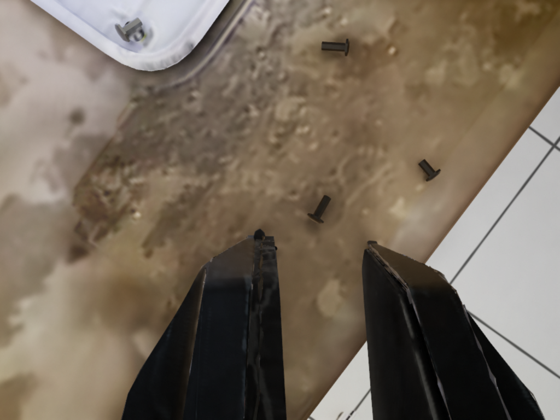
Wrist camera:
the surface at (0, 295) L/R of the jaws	left
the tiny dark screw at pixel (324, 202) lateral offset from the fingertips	right by 0.004 m
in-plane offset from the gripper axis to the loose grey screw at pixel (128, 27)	left by 0.040 m / up by 0.033 m
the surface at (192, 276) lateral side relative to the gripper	left
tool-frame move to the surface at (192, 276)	left by 0.029 m / down by 0.026 m / forward by 0.024 m
